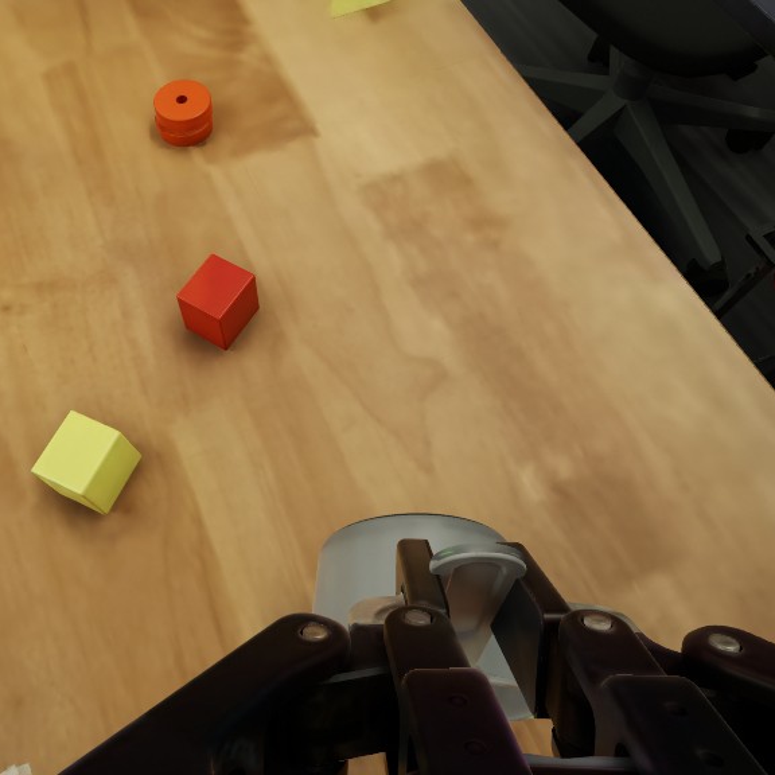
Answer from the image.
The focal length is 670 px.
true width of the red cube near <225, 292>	4.1 centimetres
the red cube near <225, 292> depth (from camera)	34.5 centimetres
